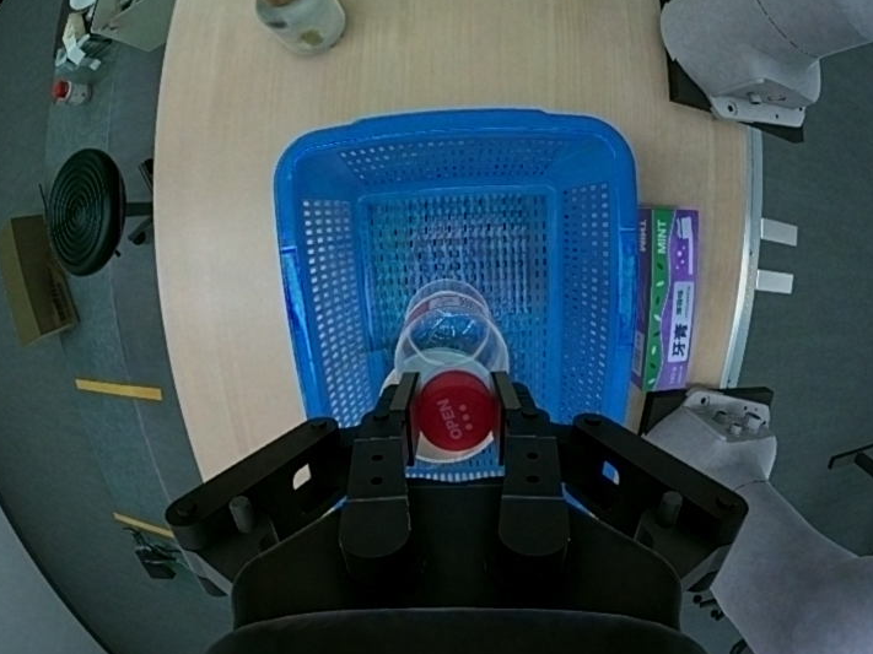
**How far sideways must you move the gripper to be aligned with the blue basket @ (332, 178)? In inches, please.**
left 4.2

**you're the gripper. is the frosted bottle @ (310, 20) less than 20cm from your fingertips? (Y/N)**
N

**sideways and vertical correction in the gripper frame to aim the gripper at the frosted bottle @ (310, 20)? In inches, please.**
left 5.1; up 10.6

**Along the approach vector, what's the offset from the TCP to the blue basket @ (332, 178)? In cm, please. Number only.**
19.1

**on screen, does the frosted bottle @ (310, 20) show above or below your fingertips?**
above

